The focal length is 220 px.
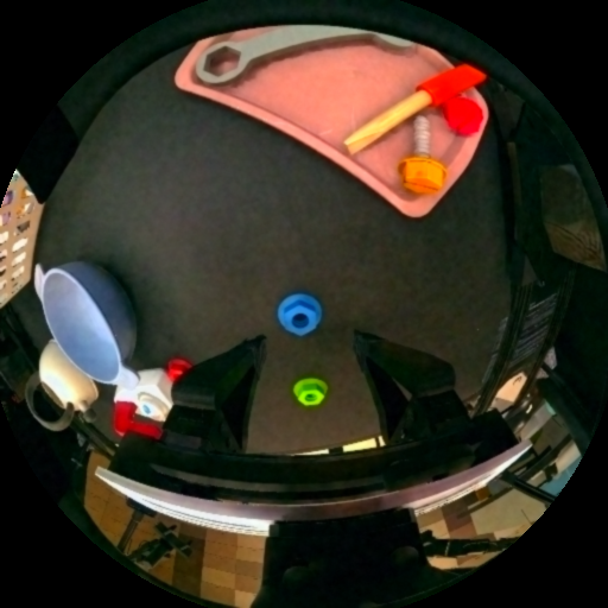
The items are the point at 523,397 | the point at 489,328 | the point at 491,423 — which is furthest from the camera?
the point at 523,397

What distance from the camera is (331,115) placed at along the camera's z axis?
0.356 feet

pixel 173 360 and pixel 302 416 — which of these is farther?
pixel 302 416

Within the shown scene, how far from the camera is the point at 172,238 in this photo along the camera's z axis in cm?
14.4

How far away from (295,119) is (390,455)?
18.2 cm

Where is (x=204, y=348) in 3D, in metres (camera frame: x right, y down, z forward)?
(-0.094, 0.042, 0.191)

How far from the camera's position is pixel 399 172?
0.127 metres

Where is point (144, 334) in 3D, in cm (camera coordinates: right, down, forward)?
(-16.4, 3.1, 18.2)

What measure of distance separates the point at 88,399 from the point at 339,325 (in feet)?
1.224

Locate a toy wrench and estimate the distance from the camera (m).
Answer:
[244, 67], 0.078 m

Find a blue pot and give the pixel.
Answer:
(90, 327)

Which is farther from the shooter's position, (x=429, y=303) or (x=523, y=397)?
(x=523, y=397)

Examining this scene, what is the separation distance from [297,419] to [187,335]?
6.48 inches

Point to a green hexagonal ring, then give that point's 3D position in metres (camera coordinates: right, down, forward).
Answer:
(305, 387), at (0.002, 0.082, 0.205)

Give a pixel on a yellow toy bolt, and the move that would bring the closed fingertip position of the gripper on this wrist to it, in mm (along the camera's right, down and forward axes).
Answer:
(423, 166), offset (68, -106, -48)

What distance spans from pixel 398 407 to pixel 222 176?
0.179 m

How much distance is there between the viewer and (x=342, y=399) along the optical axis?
0.231 meters

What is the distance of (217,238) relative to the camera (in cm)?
14.7

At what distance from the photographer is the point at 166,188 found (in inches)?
4.95

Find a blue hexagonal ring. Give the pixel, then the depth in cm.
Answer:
(312, 308), 16.6 cm

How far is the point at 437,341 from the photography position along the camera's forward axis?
0.201 meters

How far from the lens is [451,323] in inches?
7.54

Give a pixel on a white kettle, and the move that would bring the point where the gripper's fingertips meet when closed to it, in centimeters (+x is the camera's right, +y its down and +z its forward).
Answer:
(65, 375), offset (-32.9, 7.5, 1.0)
